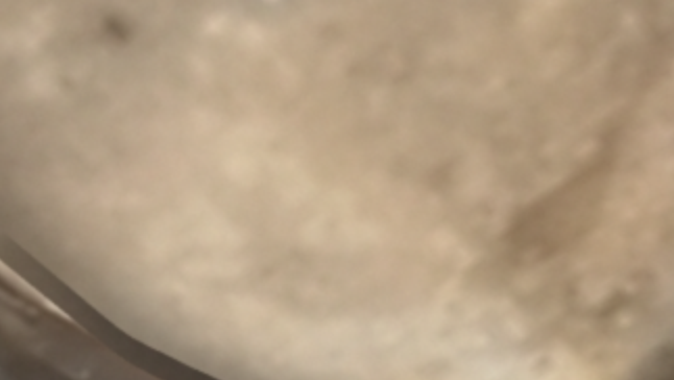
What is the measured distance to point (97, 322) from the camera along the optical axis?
21.9 cm

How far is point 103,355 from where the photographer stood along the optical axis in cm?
21.6

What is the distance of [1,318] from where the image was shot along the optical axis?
0.211 m

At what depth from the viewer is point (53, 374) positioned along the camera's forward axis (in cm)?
21.7

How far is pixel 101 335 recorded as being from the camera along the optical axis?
216mm

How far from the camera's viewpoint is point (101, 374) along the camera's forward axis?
0.217m

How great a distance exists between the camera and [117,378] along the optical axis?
0.715 ft
